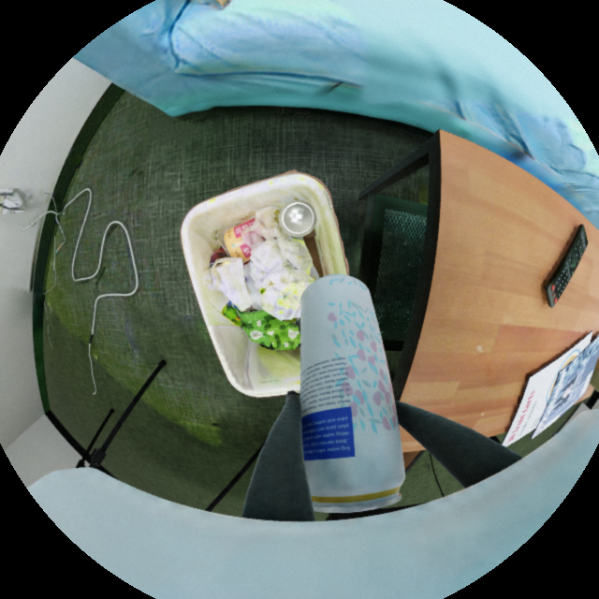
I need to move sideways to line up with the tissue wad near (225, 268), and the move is 14.2 cm left.
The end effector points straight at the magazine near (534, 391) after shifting 41.3 cm right and 9.6 cm down.
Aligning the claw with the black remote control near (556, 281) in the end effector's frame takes 34.7 cm right and 9.9 cm up.
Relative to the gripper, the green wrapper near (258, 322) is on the left.
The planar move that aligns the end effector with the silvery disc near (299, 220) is 2.7 cm left and 20.5 cm up.
